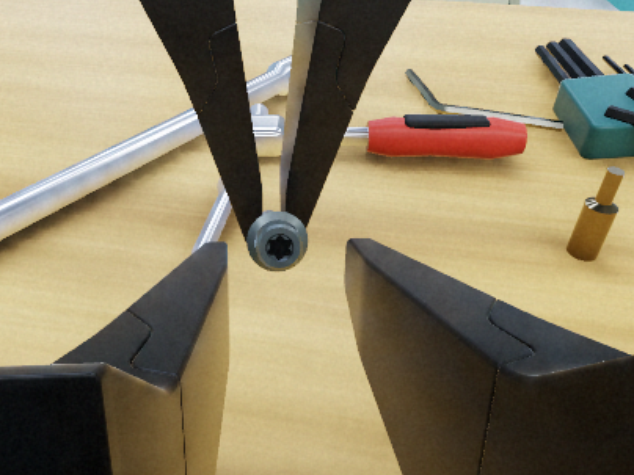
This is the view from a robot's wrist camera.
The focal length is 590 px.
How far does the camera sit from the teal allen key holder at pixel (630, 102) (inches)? ~12.5 inches
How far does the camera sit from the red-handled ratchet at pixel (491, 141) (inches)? ~11.4 inches
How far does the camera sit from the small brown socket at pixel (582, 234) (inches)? ~9.3 inches
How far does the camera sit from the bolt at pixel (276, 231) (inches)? ~4.7 inches
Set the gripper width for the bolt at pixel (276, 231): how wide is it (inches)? ~0.5 inches
